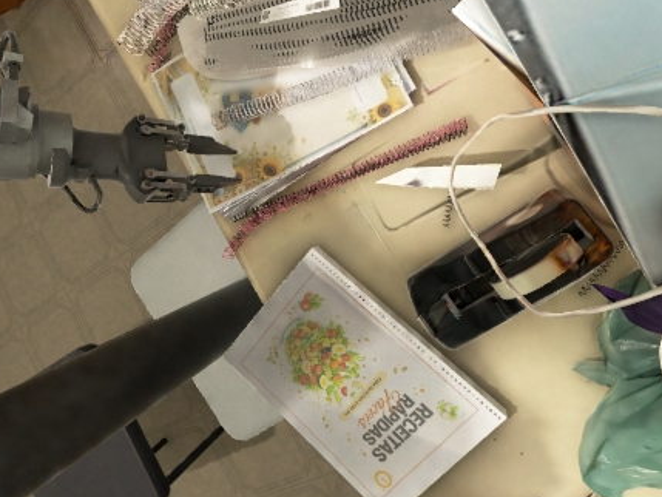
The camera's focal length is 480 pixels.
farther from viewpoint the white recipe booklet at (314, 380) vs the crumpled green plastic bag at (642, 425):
white recipe booklet
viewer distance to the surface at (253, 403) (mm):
1242
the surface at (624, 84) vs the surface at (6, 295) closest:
surface at (624, 84)
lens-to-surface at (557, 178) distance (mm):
525
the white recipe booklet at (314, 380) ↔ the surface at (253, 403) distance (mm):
668
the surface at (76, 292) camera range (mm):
1730
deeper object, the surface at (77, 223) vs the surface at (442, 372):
surface at (77, 223)
